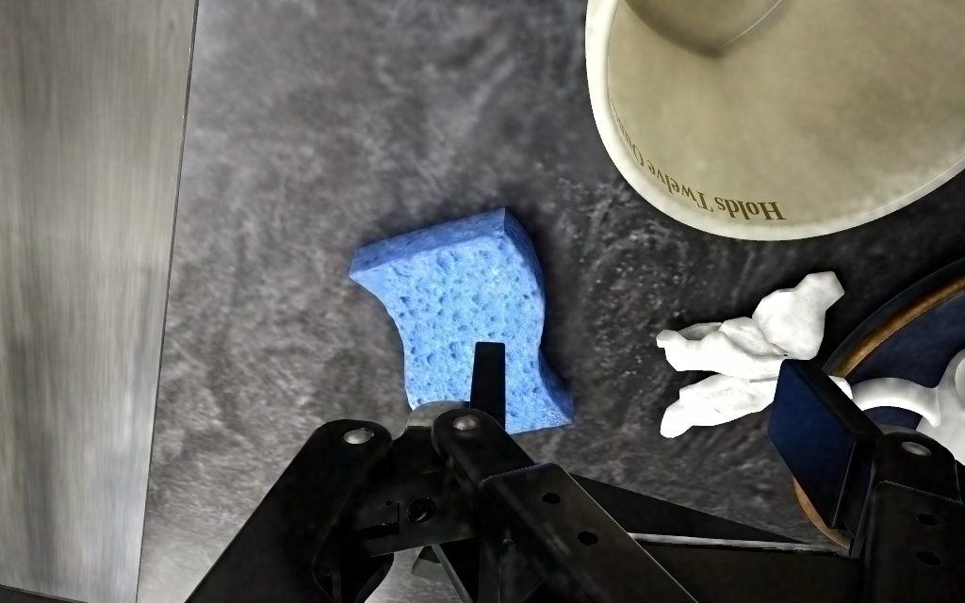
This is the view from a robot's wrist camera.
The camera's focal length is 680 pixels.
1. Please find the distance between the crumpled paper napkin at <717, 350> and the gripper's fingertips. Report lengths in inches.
Approximately 5.7 in
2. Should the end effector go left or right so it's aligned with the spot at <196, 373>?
Left
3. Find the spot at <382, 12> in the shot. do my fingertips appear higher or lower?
Lower
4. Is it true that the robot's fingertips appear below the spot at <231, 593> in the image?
No
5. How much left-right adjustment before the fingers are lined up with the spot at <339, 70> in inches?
Left by 3.9 in
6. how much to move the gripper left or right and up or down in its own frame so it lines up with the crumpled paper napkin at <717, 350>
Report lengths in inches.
Right by 2.3 in; down by 1.8 in
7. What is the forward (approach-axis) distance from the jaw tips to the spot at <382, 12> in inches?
Approximately 4.2 in
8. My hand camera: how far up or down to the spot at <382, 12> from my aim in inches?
Up by 3.6 in
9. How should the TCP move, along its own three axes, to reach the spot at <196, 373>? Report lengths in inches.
Left by 7.9 in; down by 3.3 in; forward by 6.6 in
